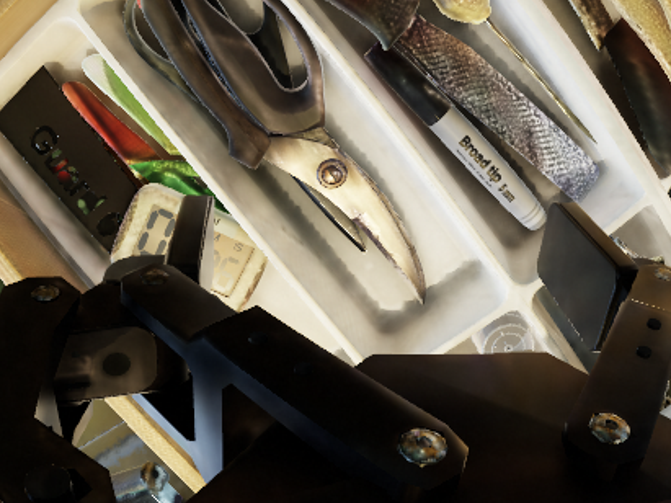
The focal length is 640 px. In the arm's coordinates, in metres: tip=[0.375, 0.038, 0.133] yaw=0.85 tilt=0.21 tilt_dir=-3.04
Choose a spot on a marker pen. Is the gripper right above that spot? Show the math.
Marker pen: at (503, 175)
Spot straight below the gripper: (366, 115)
Gap right in the image ≈ 0.078 m
Gap up in the image ≈ -0.026 m
Image right, in the arm's axes = (cos(yaw), sin(yaw)) = (cos(0.85), sin(0.85)) = (0.660, 0.751)
Image up, in the arm's axes = (-sin(yaw), cos(yaw)) = (-0.751, 0.660)
Move = gap right * image right + gap up * image up = 0.078 * (0.660, 0.751) + (-0.026) * (-0.751, 0.660) = (0.071, 0.041) m
Goal = tip + move = (0.375, 0.038) + (0.071, 0.041) = (0.446, 0.079) m
Length of the move = sqrt(0.071^2 + 0.041^2) = 0.082 m
Lined up (within 0.02 m)? 0.082 >= 0.02, so no
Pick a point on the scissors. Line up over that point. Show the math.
Scissors: at (247, 113)
Spot straight below the gripper: (366, 115)
Gap right in the image ≈ -0.063 m
Gap up in the image ≈ 0.001 m
Image right, in the arm's axes = (cos(yaw), sin(yaw)) = (cos(0.85), sin(0.85)) = (0.660, 0.751)
Image up, in the arm's axes = (-sin(yaw), cos(yaw)) = (-0.751, 0.660)
Move = gap right * image right + gap up * image up = -0.063 * (0.660, 0.751) + 0.001 * (-0.751, 0.660) = (-0.042, -0.047) m
Goal = tip + move = (0.375, 0.038) + (-0.042, -0.047) = (0.333, -0.009) m
Length of the move = sqrt((-0.042)^2 + (-0.047)^2) = 0.063 m
Lined up already (within 0.02 m)? 0.063 >= 0.02, so no
